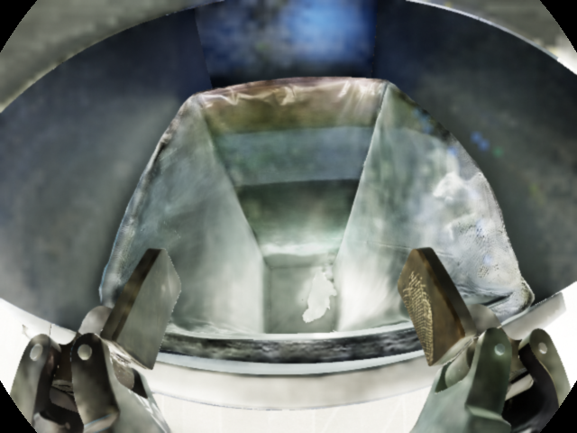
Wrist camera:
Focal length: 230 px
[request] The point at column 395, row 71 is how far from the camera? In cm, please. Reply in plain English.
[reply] Maybe 36.6 centimeters.
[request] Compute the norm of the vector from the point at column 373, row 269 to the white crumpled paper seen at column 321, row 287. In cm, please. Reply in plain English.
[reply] Estimated: 36.5 centimeters.
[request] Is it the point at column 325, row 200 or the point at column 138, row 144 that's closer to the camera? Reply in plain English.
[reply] The point at column 138, row 144 sits closer.
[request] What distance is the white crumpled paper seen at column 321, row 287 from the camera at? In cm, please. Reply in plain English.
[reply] I'd estimate 74.6 centimeters.
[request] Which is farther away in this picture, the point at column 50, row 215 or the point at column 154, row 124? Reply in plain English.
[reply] The point at column 154, row 124, I'd say.
